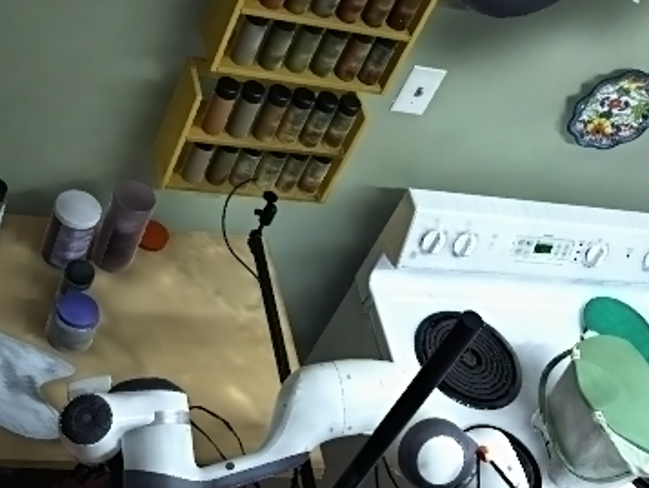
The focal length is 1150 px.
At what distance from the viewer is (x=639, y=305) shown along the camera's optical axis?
8.889 feet

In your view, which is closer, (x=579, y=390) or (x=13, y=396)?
(x=13, y=396)

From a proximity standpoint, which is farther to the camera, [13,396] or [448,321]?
[448,321]

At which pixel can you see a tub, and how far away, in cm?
[62, 325], 198.4 cm

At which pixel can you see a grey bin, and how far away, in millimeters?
[599,385], 2140 millimeters

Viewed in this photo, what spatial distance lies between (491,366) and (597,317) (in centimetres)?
32.9

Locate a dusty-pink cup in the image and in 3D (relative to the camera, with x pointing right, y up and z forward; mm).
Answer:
(128, 228), at (-355, 28, 2096)

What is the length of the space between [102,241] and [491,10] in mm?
821

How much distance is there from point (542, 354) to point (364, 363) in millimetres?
913

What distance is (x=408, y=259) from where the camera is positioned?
2311 mm

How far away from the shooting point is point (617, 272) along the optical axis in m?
2.53

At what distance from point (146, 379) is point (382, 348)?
0.82m

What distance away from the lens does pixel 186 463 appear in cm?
158.2

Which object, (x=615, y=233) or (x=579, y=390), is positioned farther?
(x=615, y=233)

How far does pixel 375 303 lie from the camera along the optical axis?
2.39 metres

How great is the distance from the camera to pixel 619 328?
8.542ft

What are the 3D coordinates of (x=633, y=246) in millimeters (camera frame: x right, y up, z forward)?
(677, -6, 2509)

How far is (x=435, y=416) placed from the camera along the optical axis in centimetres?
166.5

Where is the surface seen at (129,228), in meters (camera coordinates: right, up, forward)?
(-0.352, 0.028, 2.096)

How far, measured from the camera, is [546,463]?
2.28m
